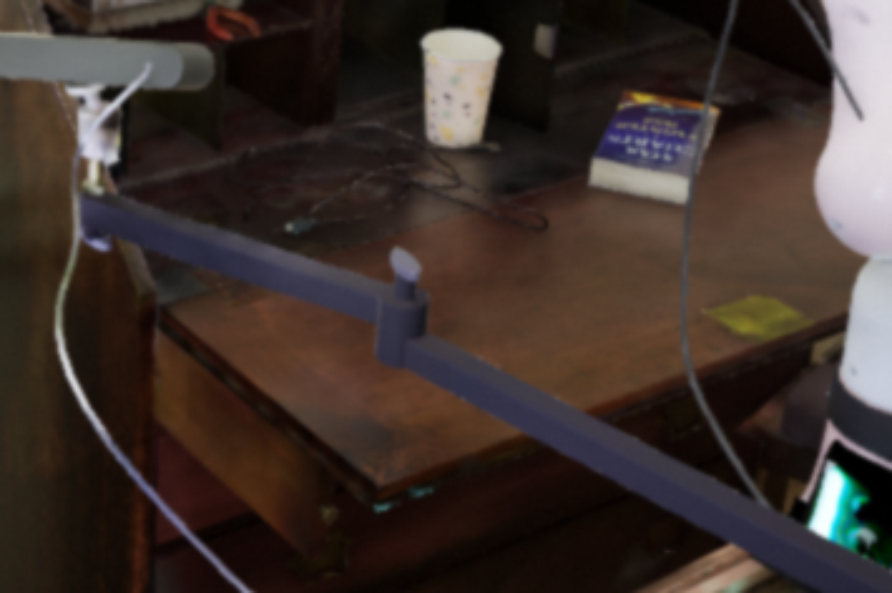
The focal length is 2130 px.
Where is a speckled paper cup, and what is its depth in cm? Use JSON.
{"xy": [446, 94], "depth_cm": 231.4}
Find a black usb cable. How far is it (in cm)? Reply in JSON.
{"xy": [297, 224], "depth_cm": 214.5}
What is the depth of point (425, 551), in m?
2.374
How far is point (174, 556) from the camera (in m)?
2.153
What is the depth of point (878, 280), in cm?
161.5
